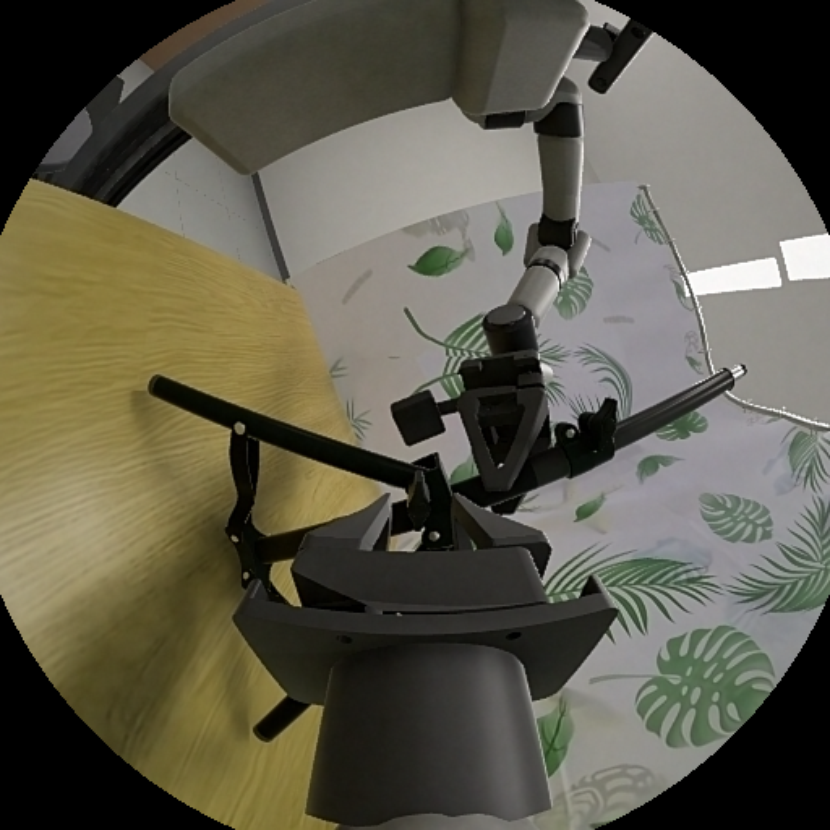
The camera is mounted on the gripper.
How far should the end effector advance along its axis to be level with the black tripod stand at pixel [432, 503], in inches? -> 0.7 inches.
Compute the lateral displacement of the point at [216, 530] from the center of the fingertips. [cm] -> Left: 16.8 centimetres.
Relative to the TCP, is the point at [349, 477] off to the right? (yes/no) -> No.
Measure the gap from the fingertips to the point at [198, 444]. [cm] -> 20.2 centimetres.
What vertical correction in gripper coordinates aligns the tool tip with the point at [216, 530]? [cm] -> Down: 6.0 centimetres.
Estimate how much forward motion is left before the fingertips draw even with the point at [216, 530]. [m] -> 0.028 metres.
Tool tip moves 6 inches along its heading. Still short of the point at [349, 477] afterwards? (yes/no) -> Yes.
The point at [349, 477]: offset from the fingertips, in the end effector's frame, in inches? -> Left: 4.8 inches, down: 7.2 inches, forward: 13.7 inches.
